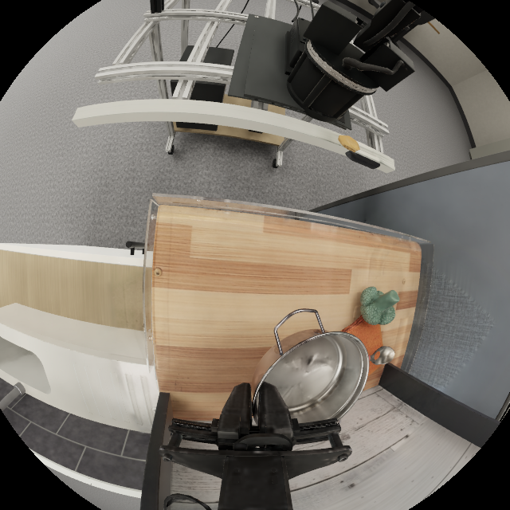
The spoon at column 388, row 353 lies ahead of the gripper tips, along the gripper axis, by 109 millimetres.
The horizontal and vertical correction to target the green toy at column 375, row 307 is 143 millimetres to the right and 37 millimetres up.
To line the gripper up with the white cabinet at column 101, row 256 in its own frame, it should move 243 millimetres to the left and 96 millimetres up.
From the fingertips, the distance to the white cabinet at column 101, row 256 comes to 295 millimetres.
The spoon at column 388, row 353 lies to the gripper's right.
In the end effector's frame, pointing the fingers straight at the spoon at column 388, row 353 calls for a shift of 202 millimetres to the right and 50 millimetres down.
